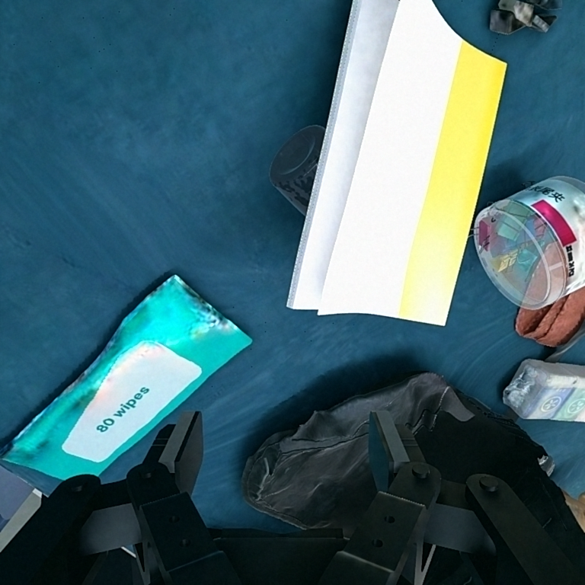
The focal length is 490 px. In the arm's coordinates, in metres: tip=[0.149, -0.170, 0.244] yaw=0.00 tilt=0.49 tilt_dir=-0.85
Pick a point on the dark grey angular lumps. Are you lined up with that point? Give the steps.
Dark grey angular lumps: at (512, 22)
Going straight down, the gripper lands at: (190, 208)
Error right in the picture ≈ 0.239 m
Error up in the picture ≈ 0.117 m
Picture right, in the arm's axes = (cos(yaw), sin(yaw)) = (cos(0.00), sin(0.00)) = (1.000, 0.000)
Picture up, in the arm's axes = (-sin(yaw), cos(yaw)) = (0.000, 1.000)
Move = error right × picture right + error up × picture up = 0.239 × (1.000, 0.000) + 0.117 × (0.000, 1.000) = (0.239, 0.117) m
Target = tip + move = (0.149, -0.170) + (0.239, 0.117) = (0.388, -0.053) m
Distance to move = √(0.239² + 0.117²) = 0.266 m
Lined up (within 0.02 m)? 0.266 ≥ 0.02, so no
